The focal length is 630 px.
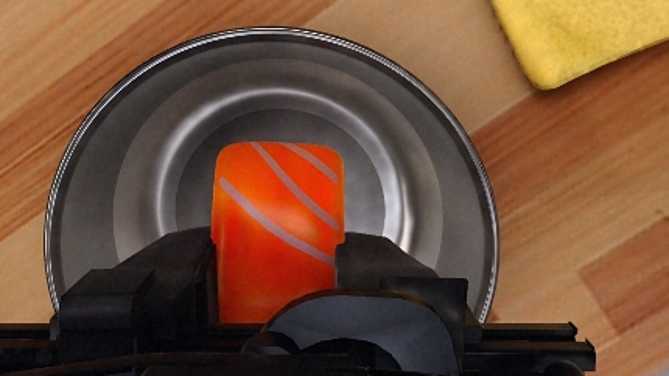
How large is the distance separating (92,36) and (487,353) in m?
0.155

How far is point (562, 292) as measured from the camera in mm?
215

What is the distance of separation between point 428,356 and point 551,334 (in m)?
0.026

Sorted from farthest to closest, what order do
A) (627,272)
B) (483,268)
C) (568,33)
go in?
(627,272), (568,33), (483,268)

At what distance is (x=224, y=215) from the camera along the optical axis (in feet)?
0.418

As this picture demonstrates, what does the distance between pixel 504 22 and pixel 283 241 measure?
108mm

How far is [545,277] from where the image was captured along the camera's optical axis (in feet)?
0.702

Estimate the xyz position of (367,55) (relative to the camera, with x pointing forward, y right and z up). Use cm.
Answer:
(14.9, 0.8, 3.2)

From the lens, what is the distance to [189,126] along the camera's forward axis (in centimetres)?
19.6

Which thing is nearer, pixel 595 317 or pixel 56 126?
pixel 56 126

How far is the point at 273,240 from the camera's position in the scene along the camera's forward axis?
12.6 cm

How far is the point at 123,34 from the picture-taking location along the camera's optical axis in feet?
0.627

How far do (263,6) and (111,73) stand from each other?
5.2cm

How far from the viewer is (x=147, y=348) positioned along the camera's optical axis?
0.091m

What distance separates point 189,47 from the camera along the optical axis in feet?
0.484

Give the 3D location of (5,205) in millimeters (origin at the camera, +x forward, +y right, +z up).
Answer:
(201, -107, -6)

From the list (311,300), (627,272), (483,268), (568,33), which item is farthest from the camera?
(627,272)

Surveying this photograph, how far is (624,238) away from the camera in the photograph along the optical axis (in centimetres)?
21.2

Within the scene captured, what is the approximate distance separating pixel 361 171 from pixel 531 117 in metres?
0.056

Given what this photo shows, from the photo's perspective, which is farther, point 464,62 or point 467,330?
point 464,62

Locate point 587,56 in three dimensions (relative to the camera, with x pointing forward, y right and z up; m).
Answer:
(0.190, 0.075, 0.039)

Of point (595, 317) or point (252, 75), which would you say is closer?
point (252, 75)

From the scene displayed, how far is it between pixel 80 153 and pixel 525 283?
146 millimetres
